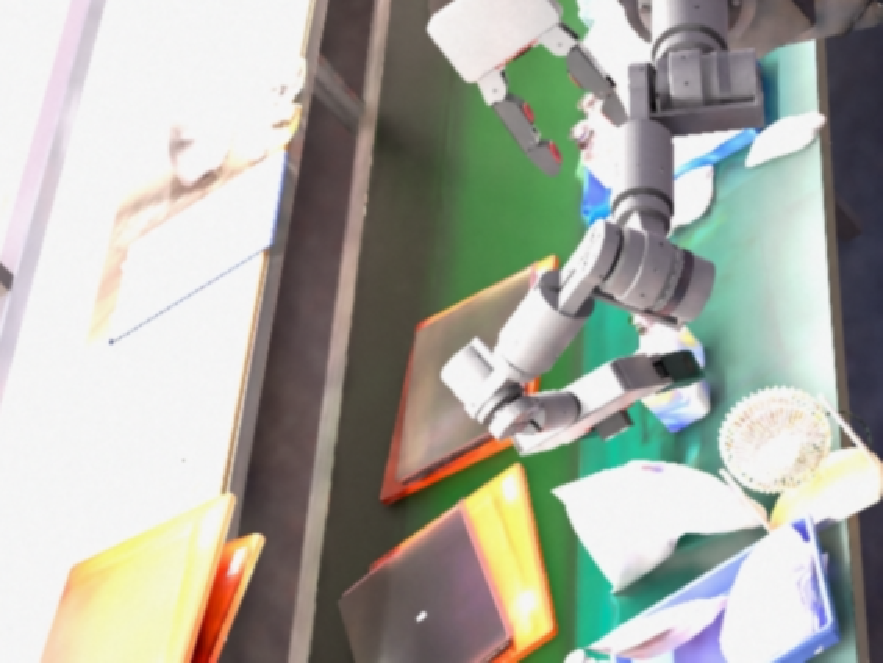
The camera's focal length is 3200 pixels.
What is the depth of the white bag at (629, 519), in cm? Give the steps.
Actual span ≈ 18.7 cm
Opposite edges: (581, 542), (717, 479)
Span in pixels = √((717 - 581)² + (542 - 479)²) = 150 px
Depth = focal length × actual span / span in pixels = 3200 × 18.7 / 150 = 398.9 cm
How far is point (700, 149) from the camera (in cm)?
464.8
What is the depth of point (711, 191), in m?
4.63
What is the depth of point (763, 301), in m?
4.34
